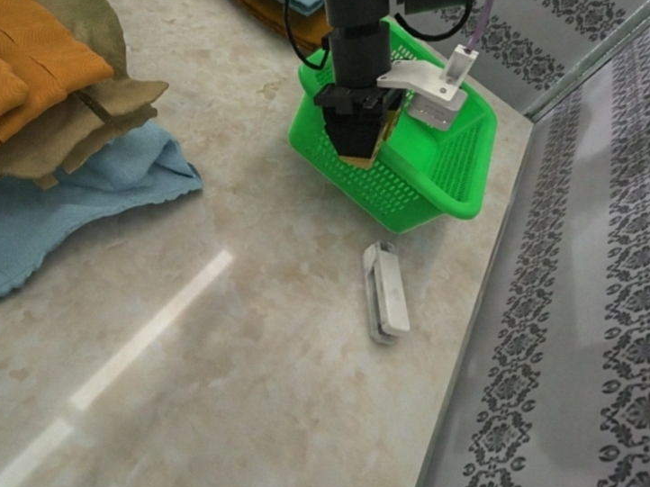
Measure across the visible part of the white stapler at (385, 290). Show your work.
Actual size ≈ 12.5 cm
Edge pixels: (381, 240), (391, 343)
Size in pixels = √((391 - 381)² + (343 - 240)²) = 103 px
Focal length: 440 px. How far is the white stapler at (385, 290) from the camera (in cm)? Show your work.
Depth = focal length × actual size / size in pixels = 440 × 12.5 / 103 = 53.4 cm
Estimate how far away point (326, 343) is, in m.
0.48
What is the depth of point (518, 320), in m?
0.52
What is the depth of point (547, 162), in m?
0.79
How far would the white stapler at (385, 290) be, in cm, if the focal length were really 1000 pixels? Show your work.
Depth = focal length × actual size / size in pixels = 1000 × 12.5 / 103 = 121.4 cm
